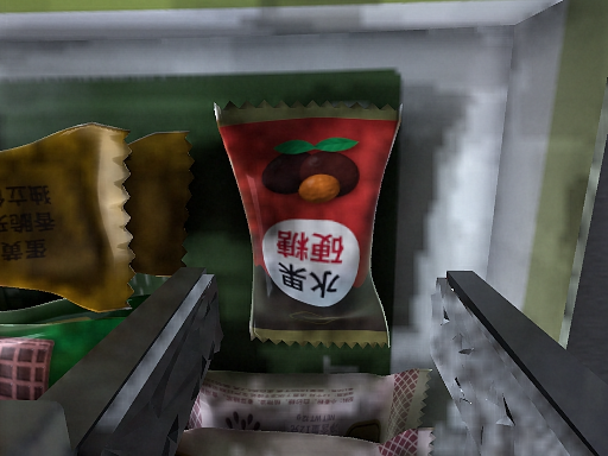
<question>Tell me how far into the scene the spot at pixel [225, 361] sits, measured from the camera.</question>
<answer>Approximately 0.126 m</answer>
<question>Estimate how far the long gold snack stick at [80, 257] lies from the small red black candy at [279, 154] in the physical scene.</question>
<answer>Approximately 0.047 m</answer>
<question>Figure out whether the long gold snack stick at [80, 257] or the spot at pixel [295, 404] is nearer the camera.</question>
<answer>The long gold snack stick at [80, 257]</answer>
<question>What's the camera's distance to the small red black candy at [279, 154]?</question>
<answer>Approximately 0.094 m</answer>
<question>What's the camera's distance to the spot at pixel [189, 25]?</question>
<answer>Approximately 0.089 m</answer>
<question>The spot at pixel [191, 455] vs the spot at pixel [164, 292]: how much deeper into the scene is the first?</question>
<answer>Approximately 0.038 m</answer>
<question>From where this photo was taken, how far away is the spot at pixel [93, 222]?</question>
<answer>Approximately 0.081 m</answer>
